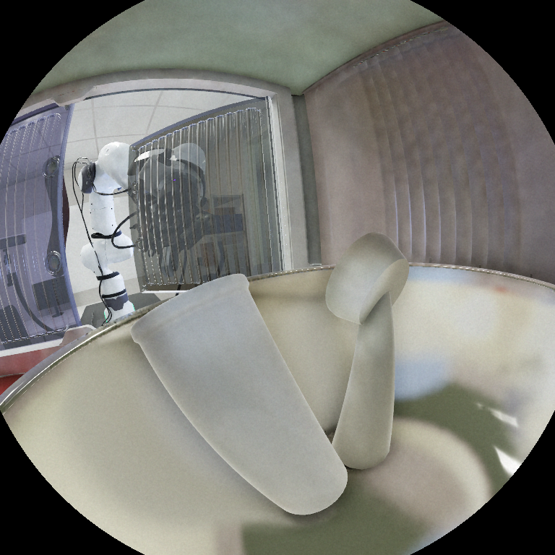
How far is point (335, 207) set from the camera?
0.601 ft

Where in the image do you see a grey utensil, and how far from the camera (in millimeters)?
(368, 431), 60 millimeters

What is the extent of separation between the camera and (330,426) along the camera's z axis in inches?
3.36

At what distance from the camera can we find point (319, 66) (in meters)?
0.12

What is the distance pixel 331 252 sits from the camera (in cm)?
20.2

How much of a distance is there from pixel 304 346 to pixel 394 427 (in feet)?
0.22

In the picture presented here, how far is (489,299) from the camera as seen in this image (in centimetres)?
6.7

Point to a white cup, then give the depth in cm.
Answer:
(277, 431), 4.0 cm

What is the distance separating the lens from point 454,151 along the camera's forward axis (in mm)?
83

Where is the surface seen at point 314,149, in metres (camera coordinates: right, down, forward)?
(0.038, -0.131, 0.187)

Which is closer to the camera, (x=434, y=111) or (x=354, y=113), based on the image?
(x=434, y=111)

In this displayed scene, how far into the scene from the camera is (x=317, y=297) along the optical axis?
0.10 m

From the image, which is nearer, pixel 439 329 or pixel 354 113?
pixel 439 329

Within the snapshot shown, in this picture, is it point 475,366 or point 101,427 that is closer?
point 101,427

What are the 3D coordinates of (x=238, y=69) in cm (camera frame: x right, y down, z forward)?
(-3.5, -19.1, 12.4)

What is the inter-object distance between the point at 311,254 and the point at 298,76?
7.62 inches

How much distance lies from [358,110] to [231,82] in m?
0.12

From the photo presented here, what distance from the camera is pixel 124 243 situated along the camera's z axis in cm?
71.0

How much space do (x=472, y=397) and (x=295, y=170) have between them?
0.717ft
